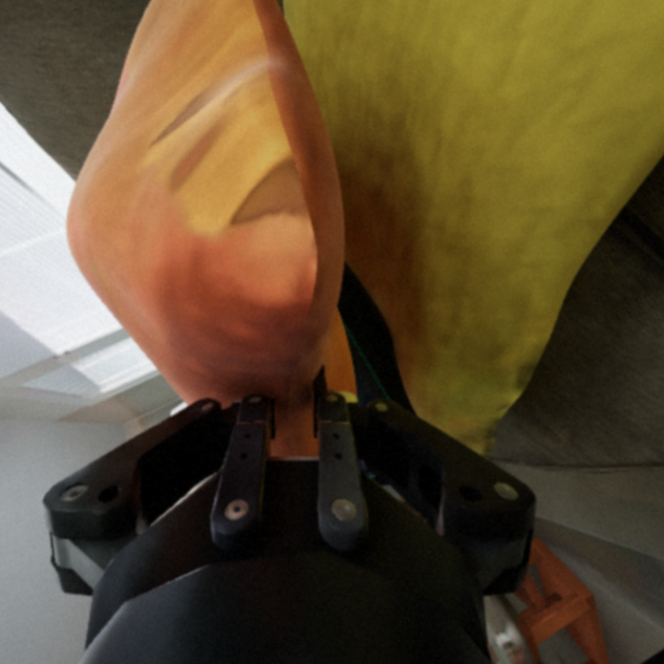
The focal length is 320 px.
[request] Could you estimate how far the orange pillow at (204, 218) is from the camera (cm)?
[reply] Roughly 6.4 centimetres
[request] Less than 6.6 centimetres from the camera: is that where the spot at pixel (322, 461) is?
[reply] No
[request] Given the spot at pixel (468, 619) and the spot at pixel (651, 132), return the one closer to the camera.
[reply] The spot at pixel (468, 619)
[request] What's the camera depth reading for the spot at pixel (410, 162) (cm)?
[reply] Roughly 18.9 centimetres
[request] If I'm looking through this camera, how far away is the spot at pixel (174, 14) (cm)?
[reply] Roughly 12.4 centimetres
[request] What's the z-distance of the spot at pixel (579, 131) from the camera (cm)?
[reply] Roughly 12.1 centimetres
